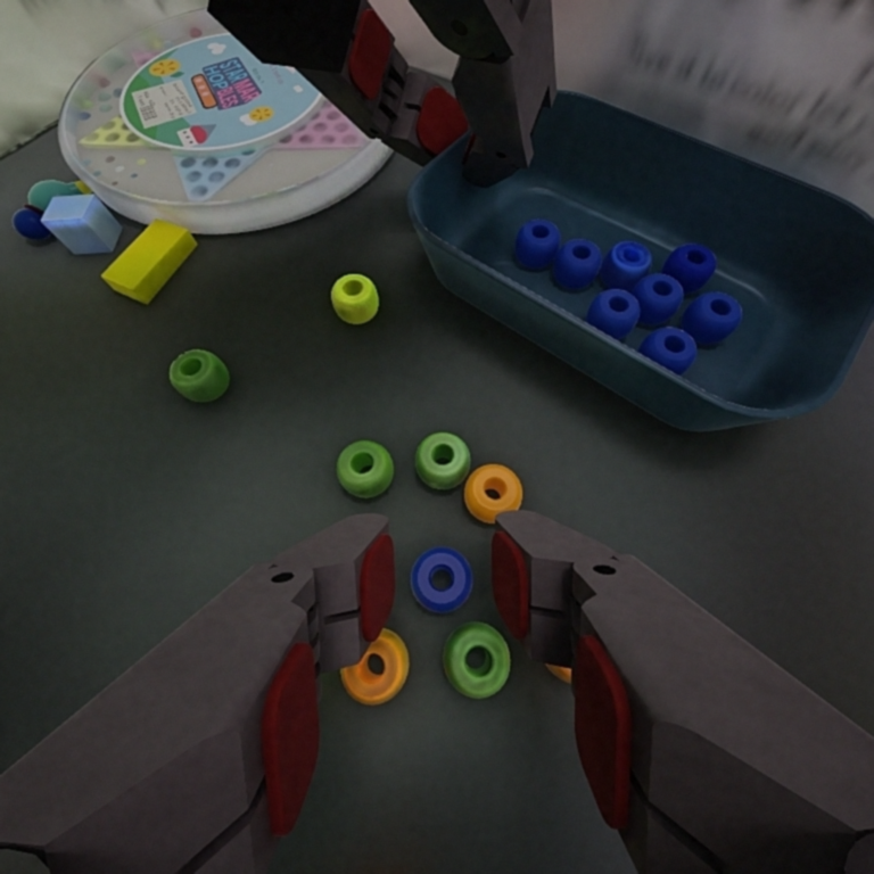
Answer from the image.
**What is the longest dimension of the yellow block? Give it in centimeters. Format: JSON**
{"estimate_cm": 6.1}

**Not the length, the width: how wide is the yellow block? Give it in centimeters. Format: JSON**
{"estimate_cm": 3.3}

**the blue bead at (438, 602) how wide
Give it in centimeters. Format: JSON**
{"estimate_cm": 2.7}

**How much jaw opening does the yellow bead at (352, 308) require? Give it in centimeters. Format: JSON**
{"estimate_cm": 2.7}

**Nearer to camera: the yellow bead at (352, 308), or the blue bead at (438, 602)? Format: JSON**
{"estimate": "blue bead"}

